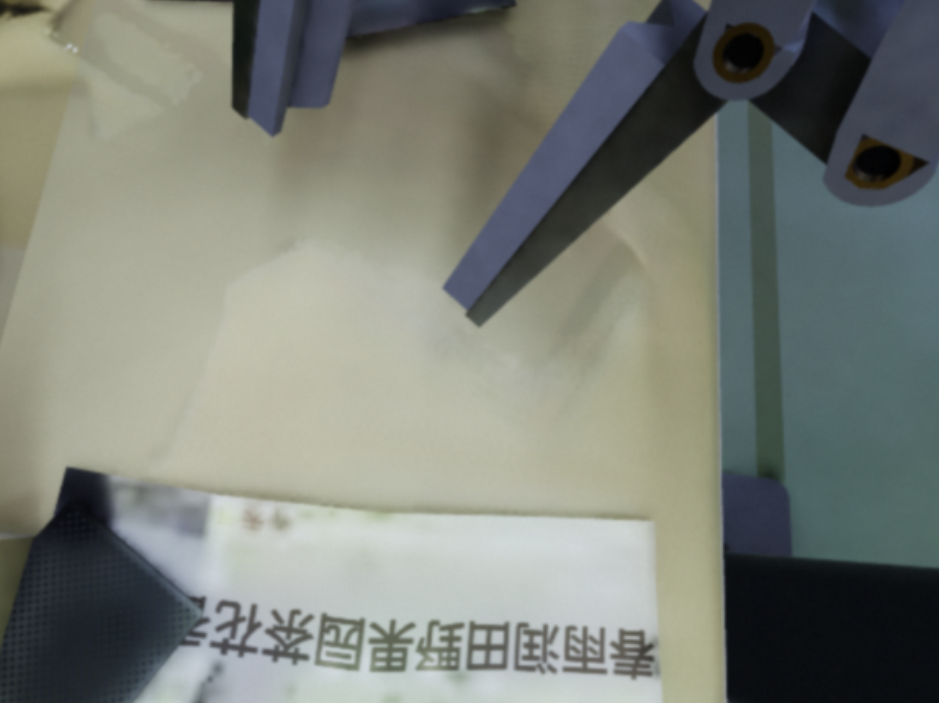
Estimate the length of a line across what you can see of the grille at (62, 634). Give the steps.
Real size ≈ 4.5 cm
Opposite edges: (16, 596), (137, 695)
Apparent size = sqrt((137 - 16)^2 + (695 - 596)^2) = 156 px
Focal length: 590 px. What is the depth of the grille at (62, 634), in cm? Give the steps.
Distance = focal length * real size / apparent size = 590 * 4.5 / 156 = 17.0 cm
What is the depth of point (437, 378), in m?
0.20
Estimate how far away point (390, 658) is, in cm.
17.5
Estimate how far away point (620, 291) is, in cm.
21.0
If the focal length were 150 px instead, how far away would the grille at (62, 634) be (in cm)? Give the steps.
Distance = focal length * real size / apparent size = 150 * 4.5 / 156 = 4.3 cm
